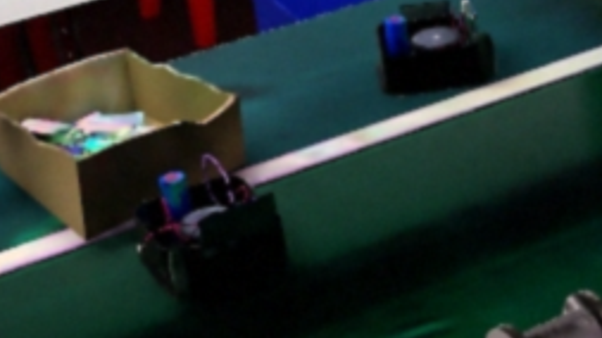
<question>Distance of point <460, 122> from the lens?</question>
<answer>1.49 m.</answer>
<question>Does point <429, 101> fall at a range of less than 0.62 m from the camera? (Y/N)</question>
<answer>N.</answer>
<question>Which is nearest the camera out of point <301, 317> and point <362, 65>?</question>
<answer>Point <301, 317>.</answer>
